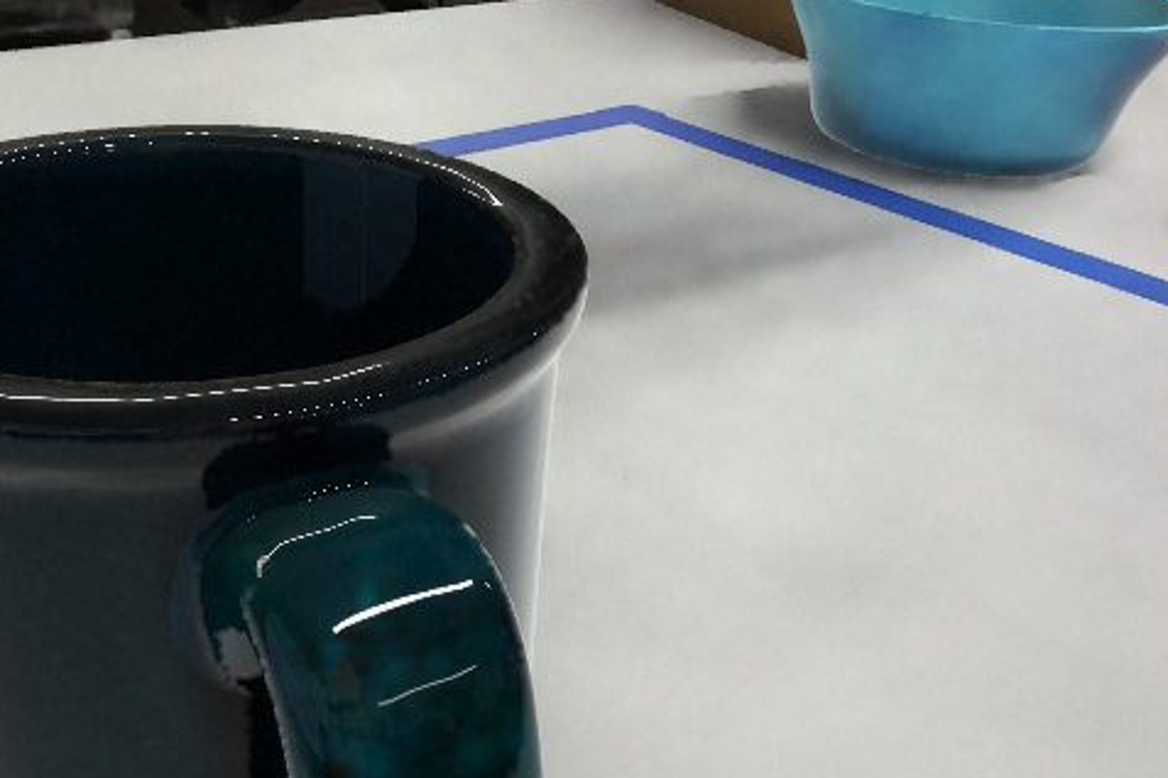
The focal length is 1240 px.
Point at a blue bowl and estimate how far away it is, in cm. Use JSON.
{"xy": [931, 47], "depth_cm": 48.9}
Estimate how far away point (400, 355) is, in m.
0.13
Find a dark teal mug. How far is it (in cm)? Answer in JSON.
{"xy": [187, 607], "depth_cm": 13.0}
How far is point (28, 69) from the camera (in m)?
0.59
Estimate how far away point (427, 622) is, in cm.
11.3
